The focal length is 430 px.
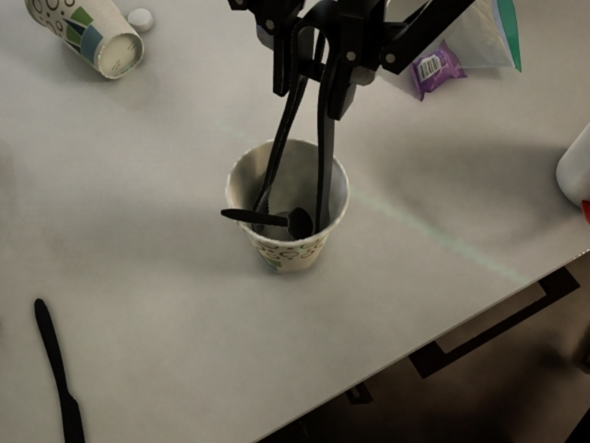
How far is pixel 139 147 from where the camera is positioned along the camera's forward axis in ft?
1.51

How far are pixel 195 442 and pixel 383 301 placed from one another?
20.1cm

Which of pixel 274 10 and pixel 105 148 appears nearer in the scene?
pixel 274 10

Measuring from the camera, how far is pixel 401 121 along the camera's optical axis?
467 millimetres

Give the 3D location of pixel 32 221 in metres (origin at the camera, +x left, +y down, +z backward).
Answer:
(0.267, 0.000, -0.424)

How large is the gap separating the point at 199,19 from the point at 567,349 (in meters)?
1.25

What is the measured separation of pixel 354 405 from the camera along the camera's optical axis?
3.741 ft

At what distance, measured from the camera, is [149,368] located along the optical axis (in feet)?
1.20

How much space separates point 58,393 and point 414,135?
1.384 ft

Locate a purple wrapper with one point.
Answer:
(426, 70)

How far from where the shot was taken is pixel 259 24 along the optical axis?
0.22 meters

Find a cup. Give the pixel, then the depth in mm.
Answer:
(95, 17), 451 mm

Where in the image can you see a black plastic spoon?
[299,226]

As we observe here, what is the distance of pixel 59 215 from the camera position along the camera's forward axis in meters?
0.43

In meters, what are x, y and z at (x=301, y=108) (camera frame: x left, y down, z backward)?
(-0.007, -0.124, -0.476)

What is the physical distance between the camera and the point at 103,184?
17.36 inches

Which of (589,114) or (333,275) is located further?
(589,114)

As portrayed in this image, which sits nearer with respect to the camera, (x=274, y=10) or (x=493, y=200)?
(x=274, y=10)

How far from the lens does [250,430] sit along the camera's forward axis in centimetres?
34.4

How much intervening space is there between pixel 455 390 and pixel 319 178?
1.08m
